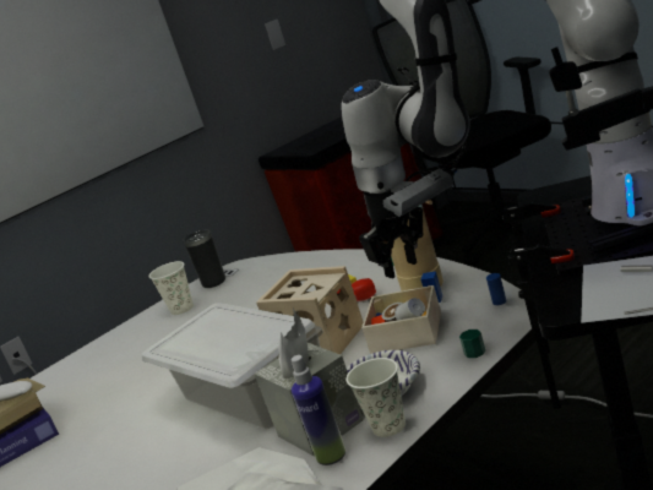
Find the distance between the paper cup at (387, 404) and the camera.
1.38 m or so.
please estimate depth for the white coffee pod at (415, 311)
That's 1.63 m.
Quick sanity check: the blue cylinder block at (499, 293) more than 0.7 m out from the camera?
yes
